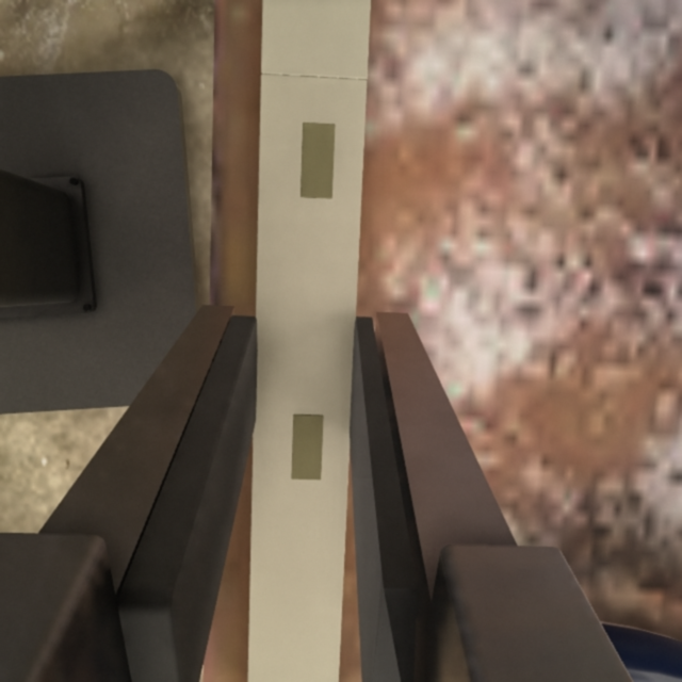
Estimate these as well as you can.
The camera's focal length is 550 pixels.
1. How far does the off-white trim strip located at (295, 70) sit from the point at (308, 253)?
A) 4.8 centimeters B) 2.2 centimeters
B)
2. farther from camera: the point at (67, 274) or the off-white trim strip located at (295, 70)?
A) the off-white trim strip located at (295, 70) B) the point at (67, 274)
B)
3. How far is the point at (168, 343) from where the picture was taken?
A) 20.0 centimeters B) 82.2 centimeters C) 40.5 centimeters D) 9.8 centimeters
B)
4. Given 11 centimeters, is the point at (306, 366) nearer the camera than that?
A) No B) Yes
B)
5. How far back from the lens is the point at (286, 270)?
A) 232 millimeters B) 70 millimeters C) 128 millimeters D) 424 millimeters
B)
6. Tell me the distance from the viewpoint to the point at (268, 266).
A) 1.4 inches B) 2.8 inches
B)
